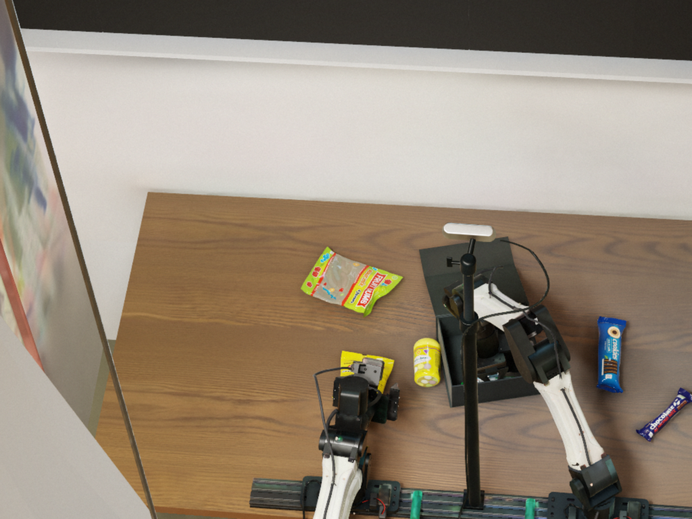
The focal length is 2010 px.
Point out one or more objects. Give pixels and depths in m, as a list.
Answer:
- blue cookie pack (609, 370): 4.190 m
- green gummy bag (349, 284): 4.376 m
- dark blue chocolate bar (654, 426): 4.127 m
- yellow cylindrical candy bottle (427, 370): 4.199 m

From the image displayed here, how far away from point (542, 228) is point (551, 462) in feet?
1.979

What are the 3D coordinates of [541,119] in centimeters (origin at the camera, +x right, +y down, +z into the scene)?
(42.3, -30.2, 434.2)

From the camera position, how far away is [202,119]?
14.699ft

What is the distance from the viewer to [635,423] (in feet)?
13.645

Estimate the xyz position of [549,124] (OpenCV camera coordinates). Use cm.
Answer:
(44.1, -29.2, 435.2)

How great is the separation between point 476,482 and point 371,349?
18.96 inches

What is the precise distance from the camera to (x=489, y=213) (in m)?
4.505

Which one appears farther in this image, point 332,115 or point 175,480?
point 332,115

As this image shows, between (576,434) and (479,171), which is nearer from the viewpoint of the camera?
(576,434)

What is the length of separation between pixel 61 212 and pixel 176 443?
807 mm

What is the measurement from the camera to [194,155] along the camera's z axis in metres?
4.586

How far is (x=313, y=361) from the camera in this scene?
169.23 inches

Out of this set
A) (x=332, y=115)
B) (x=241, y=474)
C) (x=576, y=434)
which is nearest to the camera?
(x=576, y=434)

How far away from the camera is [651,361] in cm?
424.7

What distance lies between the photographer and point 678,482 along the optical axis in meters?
4.070

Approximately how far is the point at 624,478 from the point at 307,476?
64.5 centimetres

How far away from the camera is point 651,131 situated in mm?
4329
